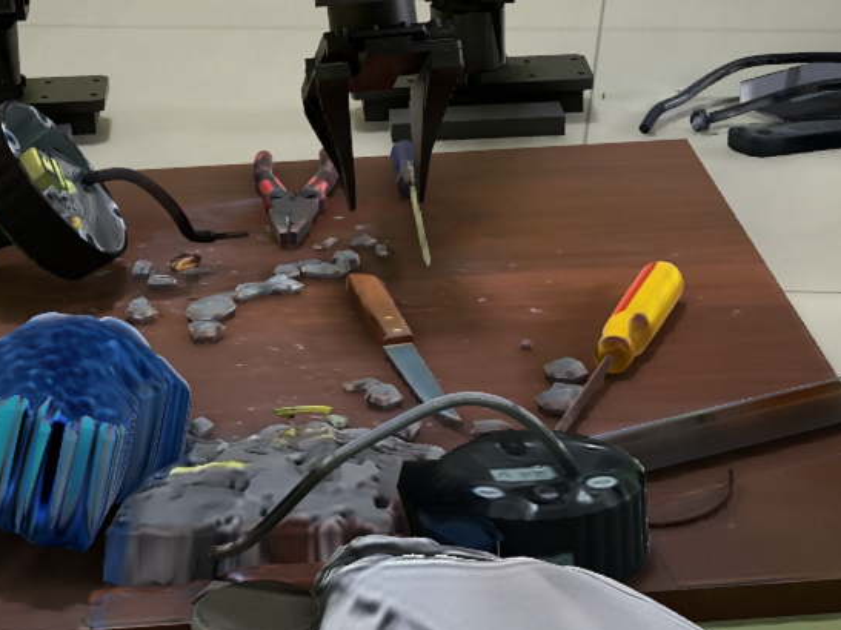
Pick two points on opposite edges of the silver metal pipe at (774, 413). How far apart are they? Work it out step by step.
True size ≈ 2.6 cm
Endpoints: (769, 393), (780, 437)
Size in pixels = √((780 - 769)² + (437 - 393)²) = 45 px
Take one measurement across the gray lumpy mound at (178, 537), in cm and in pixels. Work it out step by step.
True size ≈ 6.0 cm
Endpoints: (106, 540), (222, 536)
Size in pixels = √((222 - 106)² + (540 - 536)²) = 116 px
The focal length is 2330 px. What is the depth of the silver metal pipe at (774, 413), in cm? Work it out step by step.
Depth = focal length · true size / size in pixels = 2330 · 2.6 / 45 = 134.6 cm
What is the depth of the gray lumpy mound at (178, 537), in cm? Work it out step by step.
Depth = focal length · true size / size in pixels = 2330 · 6.0 / 116 = 120.5 cm
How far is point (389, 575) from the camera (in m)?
1.114
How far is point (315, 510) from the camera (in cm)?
123.3
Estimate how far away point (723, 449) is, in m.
1.301
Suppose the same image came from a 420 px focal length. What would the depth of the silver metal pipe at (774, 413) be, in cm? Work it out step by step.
Depth = focal length · true size / size in pixels = 420 · 2.6 / 45 = 24.3 cm
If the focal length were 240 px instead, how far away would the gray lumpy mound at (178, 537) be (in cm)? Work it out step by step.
Depth = focal length · true size / size in pixels = 240 · 6.0 / 116 = 12.4 cm
